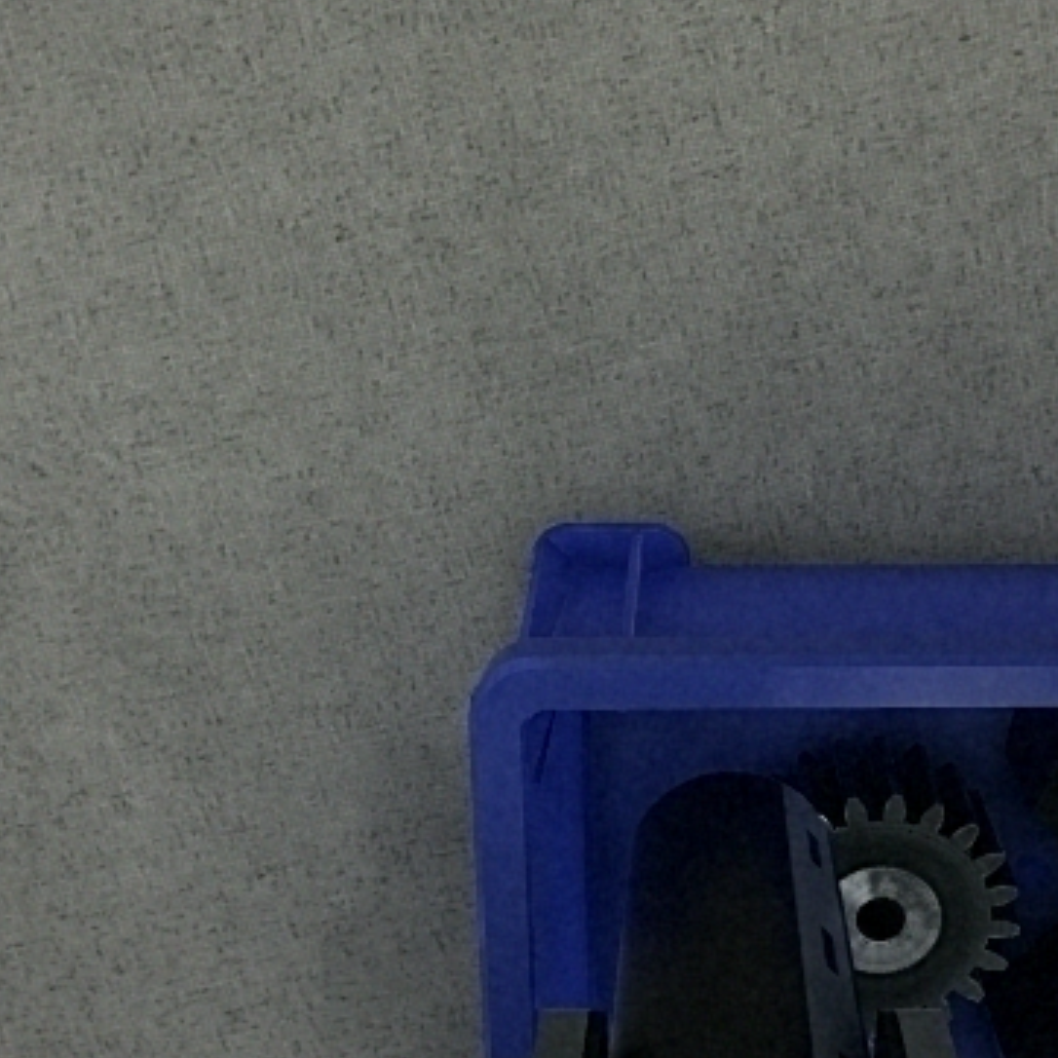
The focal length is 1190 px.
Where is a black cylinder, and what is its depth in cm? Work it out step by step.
Pixel: (717, 907)
Edges: (611, 1034), (868, 1034)
Size in pixels = 868 - 611 = 257 px
True size ~ 2.9 cm
Distance = focal length * true size / size in pixels = 1190 * 2.9 / 257 = 13.4 cm
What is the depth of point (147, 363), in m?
0.217
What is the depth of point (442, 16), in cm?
20.3
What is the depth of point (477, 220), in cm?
21.1
